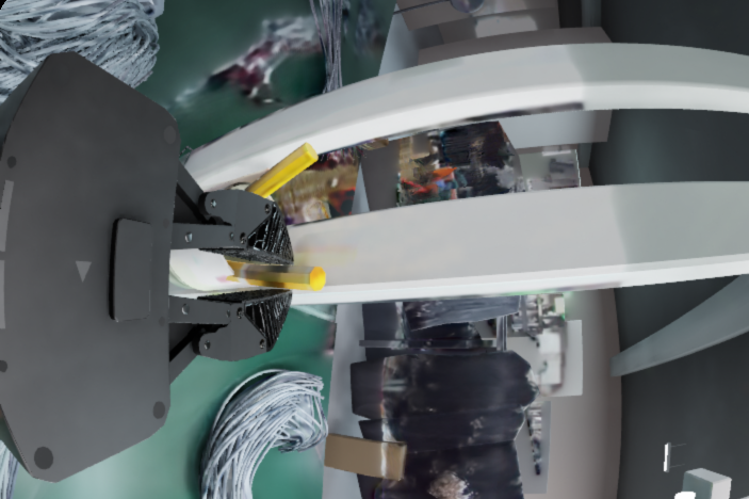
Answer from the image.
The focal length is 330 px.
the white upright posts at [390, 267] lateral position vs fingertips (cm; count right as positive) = 6.1
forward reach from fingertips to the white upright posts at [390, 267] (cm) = 2.6
